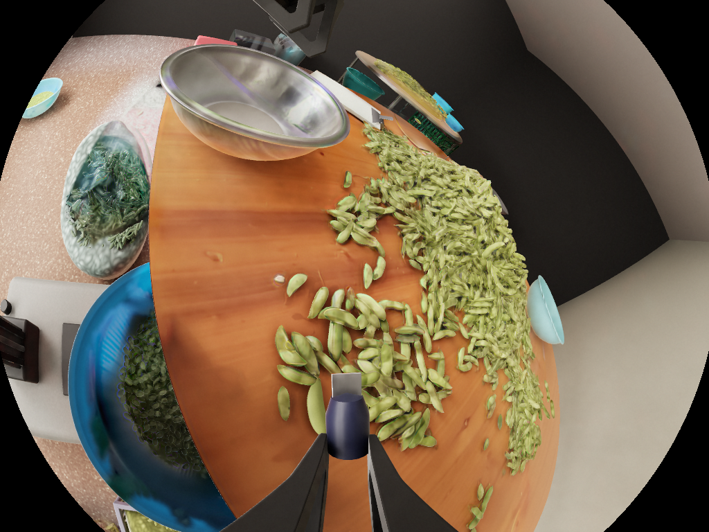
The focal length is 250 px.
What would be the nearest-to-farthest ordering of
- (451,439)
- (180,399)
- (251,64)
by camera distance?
(180,399) → (451,439) → (251,64)

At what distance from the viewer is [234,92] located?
11.02 inches

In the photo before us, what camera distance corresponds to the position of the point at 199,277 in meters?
0.17

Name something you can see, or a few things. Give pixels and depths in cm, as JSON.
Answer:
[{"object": "dark blue scraper", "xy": [352, 438], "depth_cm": 8.0}, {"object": "metal bowl", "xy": [284, 121], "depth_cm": 32.3}, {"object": "green pod", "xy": [433, 305], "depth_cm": 32.0}]

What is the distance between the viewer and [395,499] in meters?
0.05

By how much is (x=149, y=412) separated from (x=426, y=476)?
0.38 metres

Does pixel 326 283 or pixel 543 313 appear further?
pixel 543 313

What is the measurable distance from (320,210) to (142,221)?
77.2 centimetres

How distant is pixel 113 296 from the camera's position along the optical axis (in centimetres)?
21.9

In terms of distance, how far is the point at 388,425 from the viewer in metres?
0.20

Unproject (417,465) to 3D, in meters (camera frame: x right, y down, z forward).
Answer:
(0.066, 0.210, 0.200)

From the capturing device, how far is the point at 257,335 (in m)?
0.18

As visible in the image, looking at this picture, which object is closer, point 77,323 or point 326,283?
point 326,283

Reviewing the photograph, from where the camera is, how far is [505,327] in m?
0.39

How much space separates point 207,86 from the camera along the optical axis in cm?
24.1

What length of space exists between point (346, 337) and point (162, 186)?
22.5cm

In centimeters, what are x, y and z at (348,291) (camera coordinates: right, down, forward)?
(-0.6, 2.6, 25.0)

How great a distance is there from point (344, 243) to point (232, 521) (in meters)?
0.41
